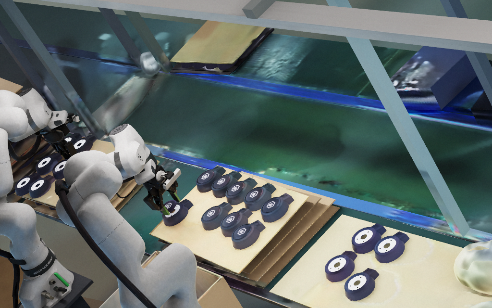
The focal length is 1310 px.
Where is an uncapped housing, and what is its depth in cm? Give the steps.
Position in the image: (331, 271)
Endpoints: (325, 275), (355, 259)
Apparent span = sqrt((355 - 325)**2 + (275 - 259)**2) = 34 px
True span ~ 10.1 cm
Distance = focal length * true span / apparent span = 1310 * 10.1 / 34 = 389.1 cm
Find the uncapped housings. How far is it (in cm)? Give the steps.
Position in the image: (350, 289)
Endpoints: (345, 293), (377, 277)
Apparent span = sqrt((377 - 345)**2 + (293 - 277)**2) = 36 px
True span ~ 10.6 cm
Distance = focal length * true span / apparent span = 1310 * 10.6 / 36 = 385.7 cm
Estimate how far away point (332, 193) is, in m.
4.270
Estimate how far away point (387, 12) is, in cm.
297.2
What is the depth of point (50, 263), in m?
4.544
